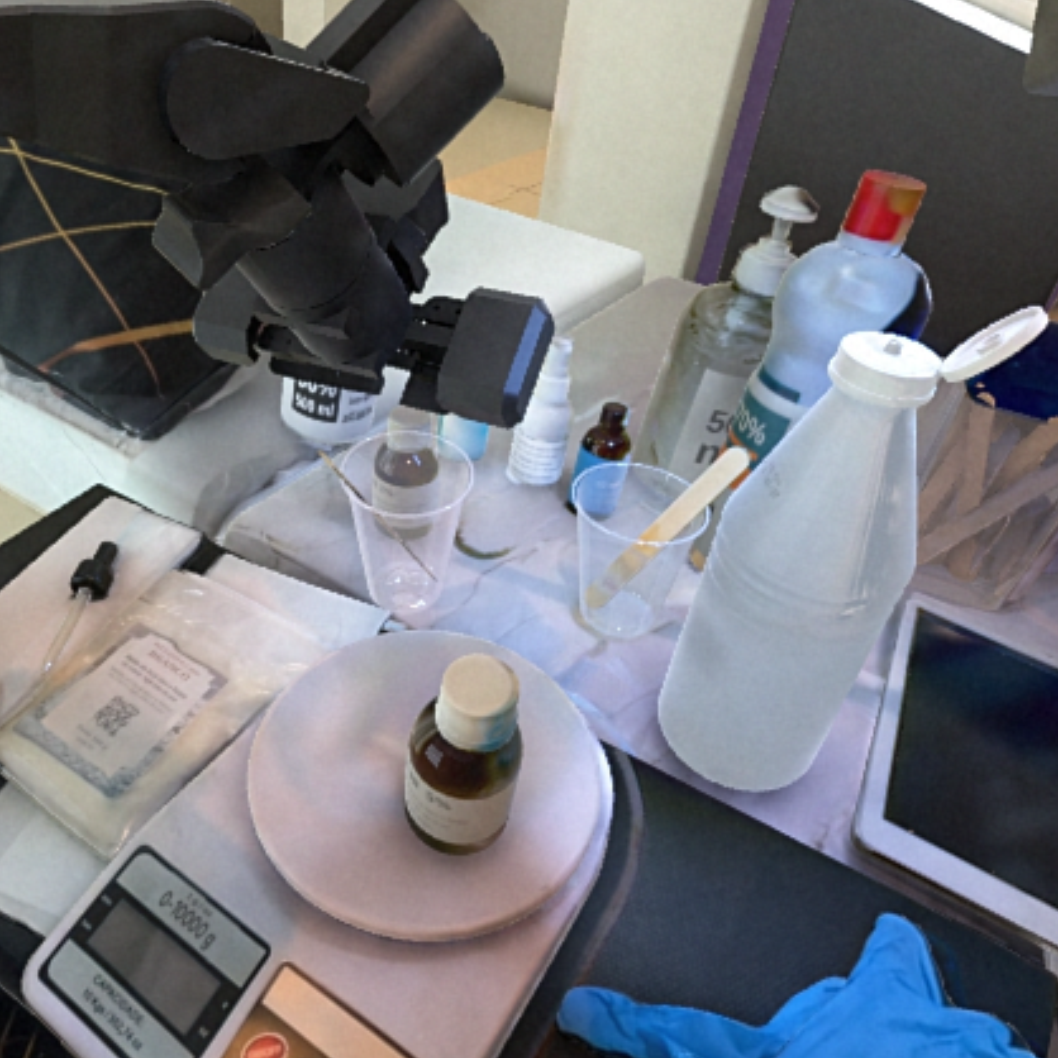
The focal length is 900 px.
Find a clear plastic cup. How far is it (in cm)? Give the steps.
Location: (626, 502)
Edge pixels: (640, 463), (640, 635)
Size in the image = 635 - 463 = 172 px
True size ≈ 9.9 cm
Distance from the camera = focal length × true size / size in the image = 900 × 9.9 / 172 = 51.8 cm
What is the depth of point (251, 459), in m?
0.656
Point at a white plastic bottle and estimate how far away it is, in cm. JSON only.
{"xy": [813, 588], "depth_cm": 35.6}
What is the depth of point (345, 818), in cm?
35.7
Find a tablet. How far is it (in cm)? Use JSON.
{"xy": [1016, 783], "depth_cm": 44.7}
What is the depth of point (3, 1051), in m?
0.381
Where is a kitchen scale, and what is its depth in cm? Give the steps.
Location: (325, 935)
Edge pixels: (207, 764), (498, 1055)
Size in the image = √((498 - 207)² + (1055 - 764)²) = 412 px
True size ≈ 16.2 cm
Distance from the camera = focal length × true size / size in the image = 900 × 16.2 / 412 = 35.4 cm
